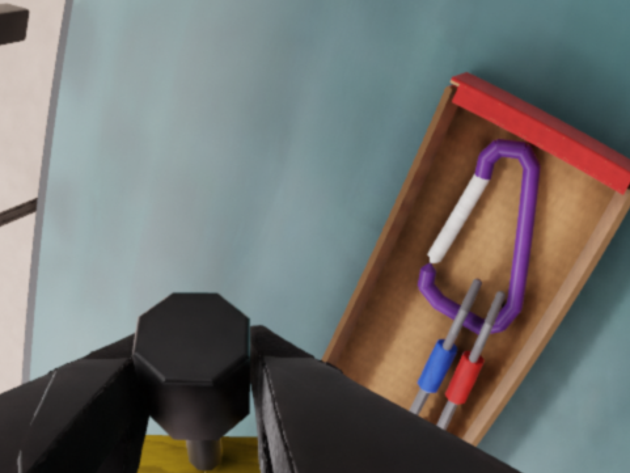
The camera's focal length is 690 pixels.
In this picture, how far from the camera is the blue climbing nut located at (x=435, y=374)? Tell me briefly.
Approximately 29.6 centimeters.
Can you tell how far the carabiner located at (x=483, y=168) is from the camera? Tell me briefly.
Close to 27.1 centimeters.
What's the camera's distance to pixel (x=98, y=429)? Tell me briefly.
About 8.9 centimeters from the camera.
